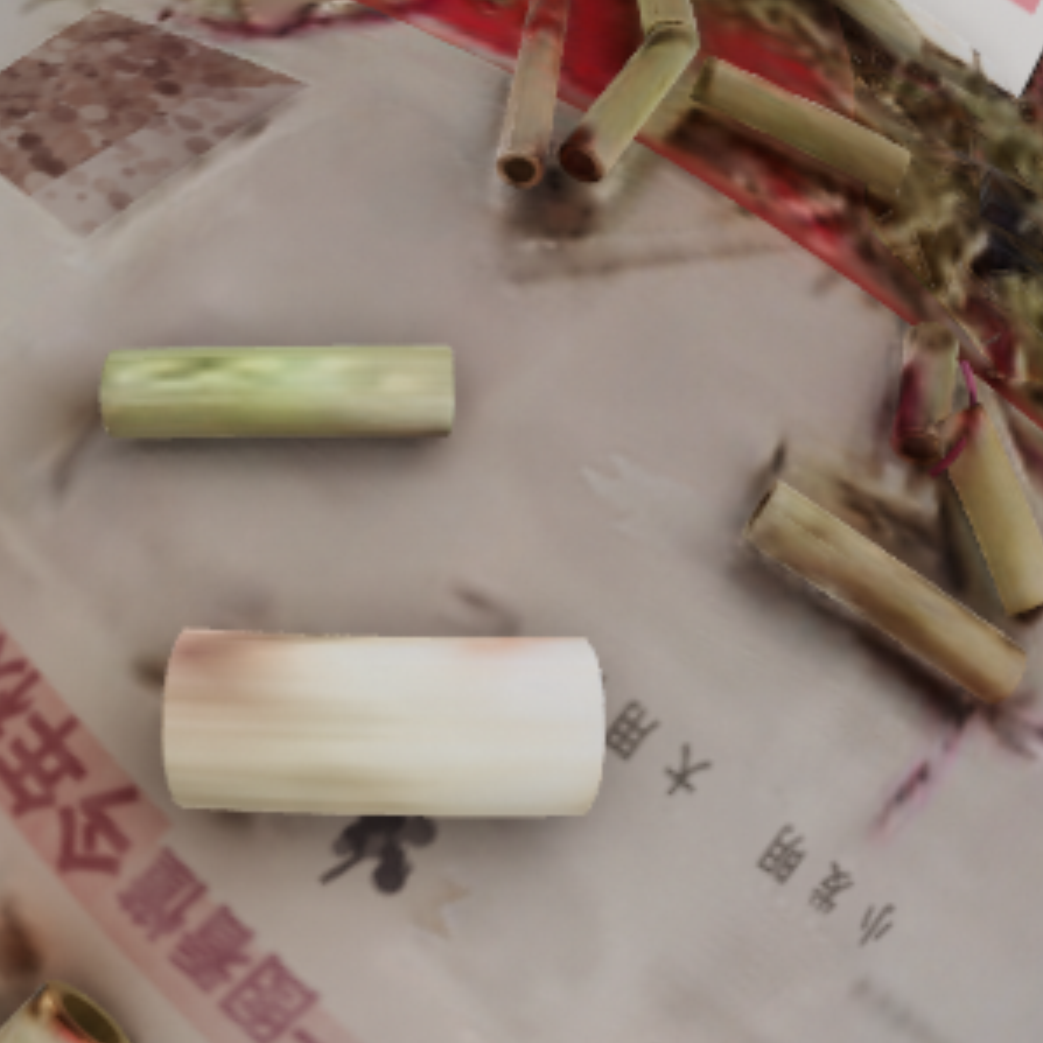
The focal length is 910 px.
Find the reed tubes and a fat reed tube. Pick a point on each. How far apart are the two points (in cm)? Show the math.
Reed tubes: pixel (964, 649), depth ≈ 15.8 cm
Fat reed tube: pixel (533, 712), depth ≈ 13.2 cm
Offset across the image ≈ 9.0 cm
Depth offset = 15.8 - 13.2 = 2.6 cm
Straight-line distance = √(offset across the image² + depth offset²) = √(9.0² + 2.6²) = 9.4 cm
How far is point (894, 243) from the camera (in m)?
0.21
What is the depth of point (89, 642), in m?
0.16
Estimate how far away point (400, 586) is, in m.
0.17
